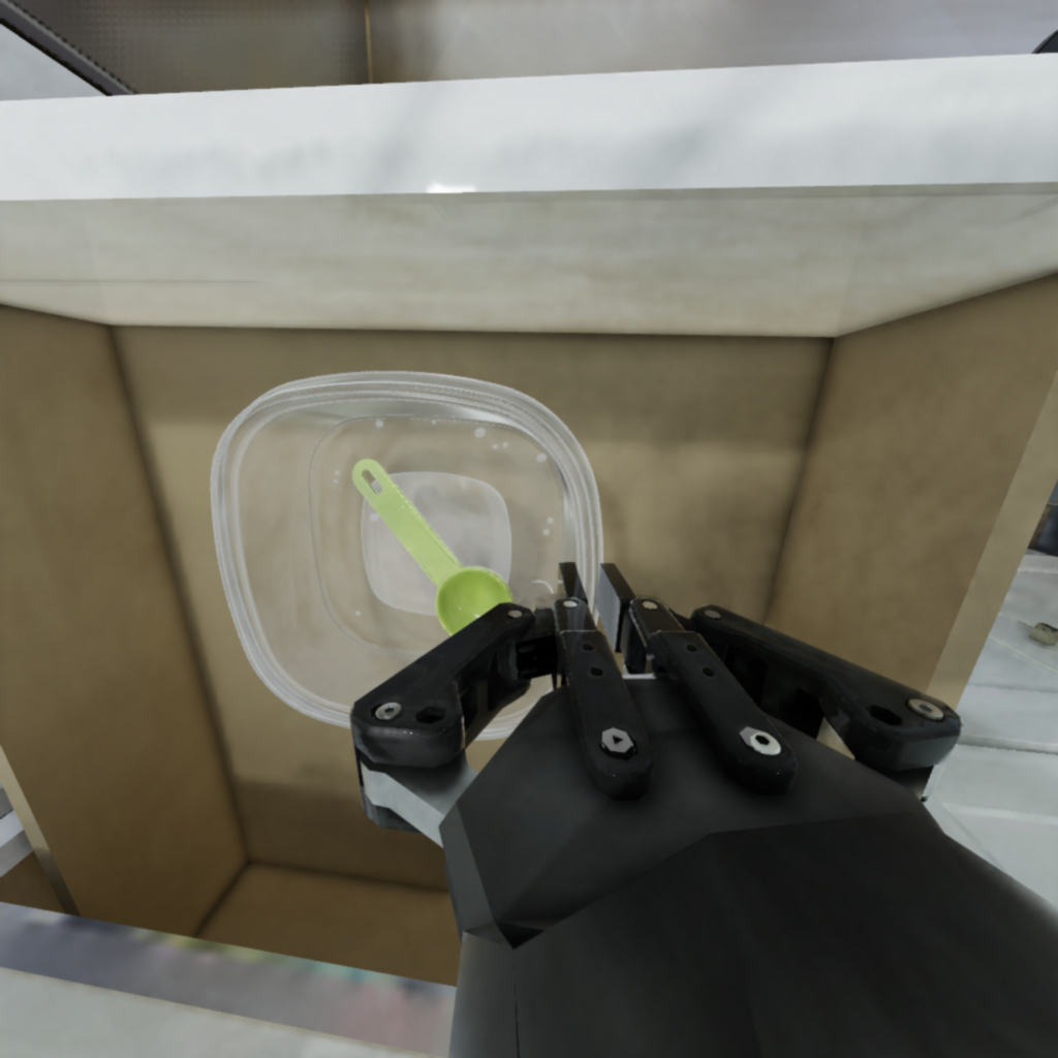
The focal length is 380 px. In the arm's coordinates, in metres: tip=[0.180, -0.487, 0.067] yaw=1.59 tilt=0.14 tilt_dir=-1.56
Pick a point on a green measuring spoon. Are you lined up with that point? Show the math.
Green measuring spoon: at (480, 590)
Going straight down, the gripper lands at: (580, 528)
Offset right in the image ≈ -0.054 m
Offset up in the image ≈ -0.024 m
Image right, in the arm's axes = (cos(yaw), sin(yaw)) = (cos(1.59), sin(1.59)) = (-0.019, 1.000)
Image up, in the arm's axes = (-sin(yaw), cos(yaw)) = (-1.000, -0.019)
Move = offset right × image right + offset up × image up = -0.054 × (-0.019, 1.000) + (-0.024) × (-1.000, -0.019) = (0.025, -0.054) m
Goal = tip + move = (0.180, -0.487) + (0.025, -0.054) = (0.205, -0.541) m
Distance to move = √(0.025² + (-0.054)²) = 0.060 m
Lined up (within 0.02 m)? 0.060 ≥ 0.02, so no
